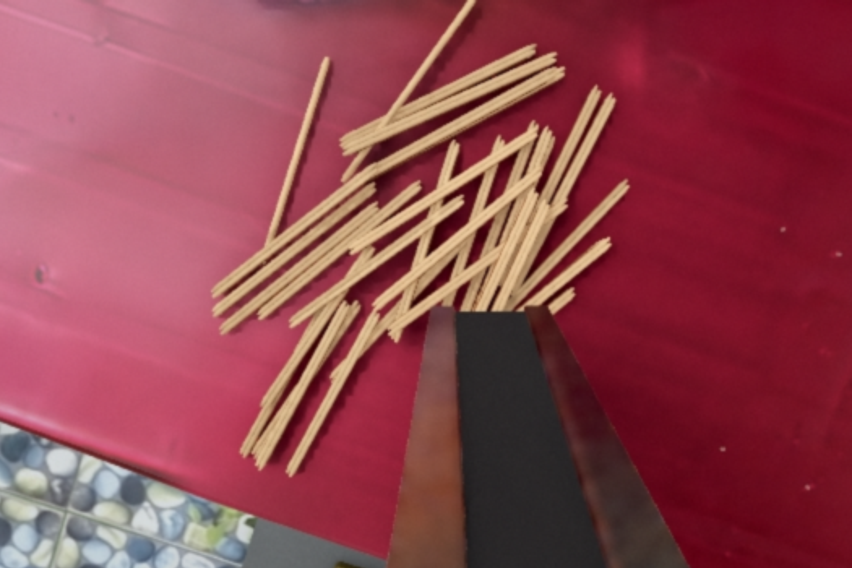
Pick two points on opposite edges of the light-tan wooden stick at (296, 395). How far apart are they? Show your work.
Physical size ~ 5.2 cm
Edge pixels: (259, 465), (345, 306)
Size in the image = sqrt((345 - 259)**2 + (465 - 306)**2) = 181 px
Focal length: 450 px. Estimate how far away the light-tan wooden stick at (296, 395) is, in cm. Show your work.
Depth = focal length * physical size / size in the image = 450 * 5.2 / 181 = 12.9 cm
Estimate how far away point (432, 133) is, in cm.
11.8
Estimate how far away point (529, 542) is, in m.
0.04
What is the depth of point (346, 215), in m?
0.12
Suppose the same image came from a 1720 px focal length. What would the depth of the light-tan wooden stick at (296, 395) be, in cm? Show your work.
Depth = focal length * physical size / size in the image = 1720 * 5.2 / 181 = 49.4 cm
